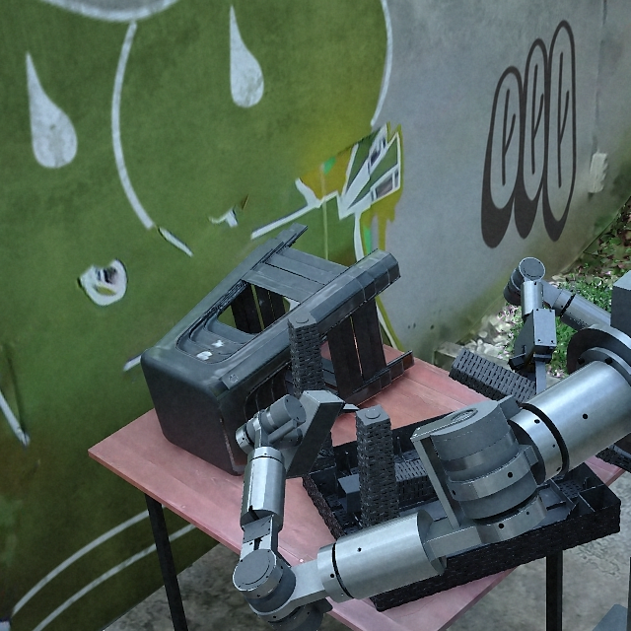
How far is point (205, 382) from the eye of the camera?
8.611 feet

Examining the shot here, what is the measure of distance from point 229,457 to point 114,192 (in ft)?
2.390

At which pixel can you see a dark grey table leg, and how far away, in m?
(306,334), 2.455 m

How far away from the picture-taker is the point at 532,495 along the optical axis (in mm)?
1687

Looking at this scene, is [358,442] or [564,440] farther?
[358,442]

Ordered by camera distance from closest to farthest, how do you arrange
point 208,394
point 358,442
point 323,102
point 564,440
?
1. point 564,440
2. point 358,442
3. point 208,394
4. point 323,102

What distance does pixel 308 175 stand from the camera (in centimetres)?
346.5

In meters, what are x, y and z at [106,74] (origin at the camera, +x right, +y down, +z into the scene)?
(-0.491, -0.568, 2.808)

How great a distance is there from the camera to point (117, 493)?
327.7 centimetres

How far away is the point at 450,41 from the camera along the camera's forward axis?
378.7 cm

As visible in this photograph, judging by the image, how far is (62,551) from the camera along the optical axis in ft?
10.450

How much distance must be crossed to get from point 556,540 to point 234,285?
986 millimetres

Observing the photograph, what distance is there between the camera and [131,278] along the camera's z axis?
3064 millimetres

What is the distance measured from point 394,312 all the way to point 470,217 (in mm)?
470

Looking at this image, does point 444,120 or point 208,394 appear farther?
point 444,120

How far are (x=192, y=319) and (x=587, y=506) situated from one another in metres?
1.000

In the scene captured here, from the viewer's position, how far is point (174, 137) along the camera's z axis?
3.022 meters

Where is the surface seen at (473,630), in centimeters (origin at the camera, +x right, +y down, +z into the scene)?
(43.5, 86.7, 327.9)
